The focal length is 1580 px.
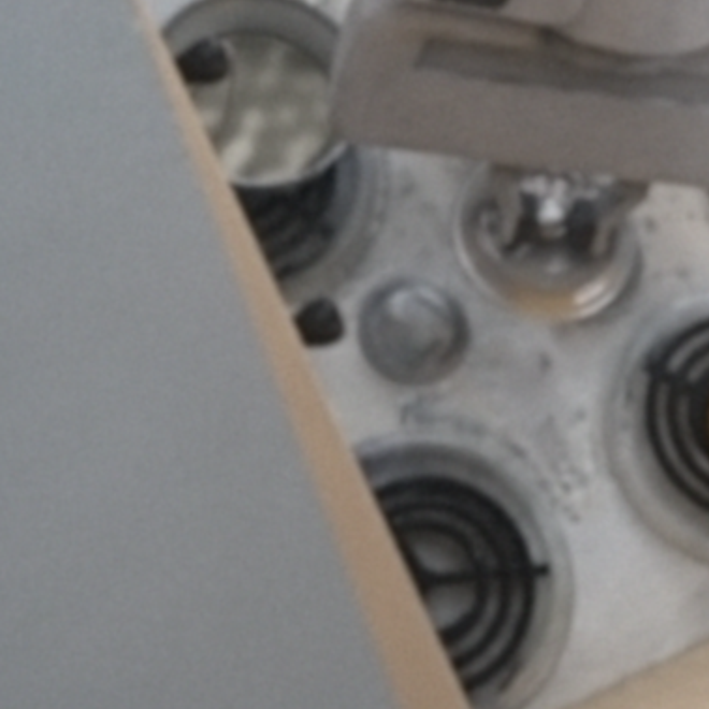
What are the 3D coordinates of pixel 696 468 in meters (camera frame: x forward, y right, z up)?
(0.683, 0.148, -0.050)

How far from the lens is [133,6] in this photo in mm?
495

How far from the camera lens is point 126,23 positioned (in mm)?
493

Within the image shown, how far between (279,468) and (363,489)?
0.083 feet

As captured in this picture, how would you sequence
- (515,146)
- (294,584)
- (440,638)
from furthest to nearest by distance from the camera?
1. (440,638)
2. (515,146)
3. (294,584)

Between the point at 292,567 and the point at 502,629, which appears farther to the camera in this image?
the point at 502,629

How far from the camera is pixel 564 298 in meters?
0.666

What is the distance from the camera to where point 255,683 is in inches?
17.33

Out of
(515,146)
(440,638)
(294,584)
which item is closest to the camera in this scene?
(294,584)

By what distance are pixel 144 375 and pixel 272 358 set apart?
37mm

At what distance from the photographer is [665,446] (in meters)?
0.685

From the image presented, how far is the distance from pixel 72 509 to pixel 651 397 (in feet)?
1.050

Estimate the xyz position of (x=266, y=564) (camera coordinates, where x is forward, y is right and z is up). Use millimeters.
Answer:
(450, -24, -59)

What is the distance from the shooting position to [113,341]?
1.520ft

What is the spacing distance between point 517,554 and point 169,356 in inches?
9.87

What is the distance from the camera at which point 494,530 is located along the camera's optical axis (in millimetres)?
666

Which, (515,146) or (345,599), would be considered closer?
(345,599)

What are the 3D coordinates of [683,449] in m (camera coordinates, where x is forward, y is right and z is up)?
(0.685, 0.143, -0.042)

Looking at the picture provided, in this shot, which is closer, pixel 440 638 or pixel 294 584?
pixel 294 584

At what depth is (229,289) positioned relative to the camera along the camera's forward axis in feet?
1.547

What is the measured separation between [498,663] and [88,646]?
253mm

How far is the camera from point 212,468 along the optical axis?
456 mm

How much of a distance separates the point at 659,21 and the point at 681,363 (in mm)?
200
